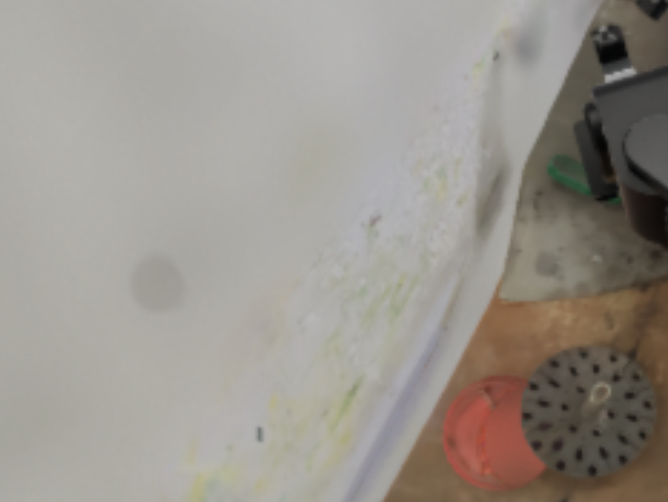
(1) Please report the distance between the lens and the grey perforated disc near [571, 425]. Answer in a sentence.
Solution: Seen from the camera, the grey perforated disc near [571, 425] lies at a depth of 502 millimetres.
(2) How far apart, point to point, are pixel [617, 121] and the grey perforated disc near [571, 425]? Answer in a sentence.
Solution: The 3D distance between pixel [617, 121] and the grey perforated disc near [571, 425] comes to 328 millimetres.
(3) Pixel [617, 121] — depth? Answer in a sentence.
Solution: The camera is separated from pixel [617, 121] by 301 millimetres.
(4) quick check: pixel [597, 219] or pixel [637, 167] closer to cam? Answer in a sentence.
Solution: Of pixel [597, 219] and pixel [637, 167], the one in front from the camera's view is pixel [637, 167].
